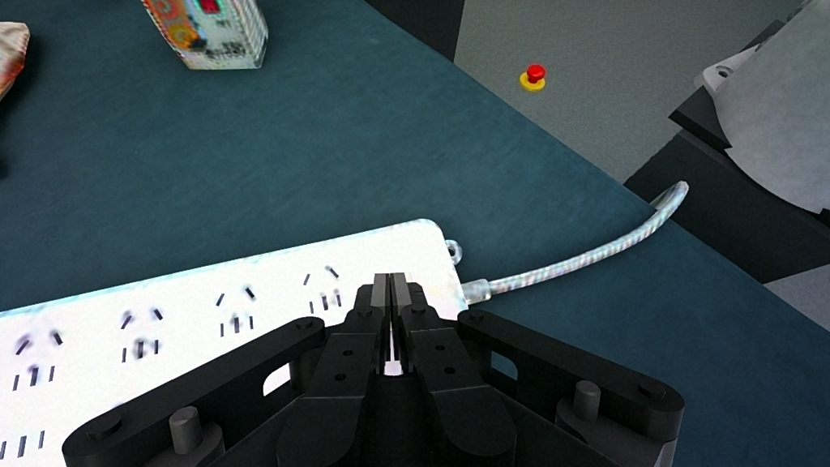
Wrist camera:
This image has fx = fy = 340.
(1) left/right + up/down from the tool axis to the spot at x=10, y=60
Use centimetres. Digits only. Positive means left and up.
Solution: [+26.7, +12.7]
(2) left or right to line up w/ the spot at x=487, y=295?
Solution: right
(3) How far must the arm move sideways so the gripper is aligned with the spot at x=498, y=287 in centimetres? Digits only. Positive means left.
Solution: -6.2
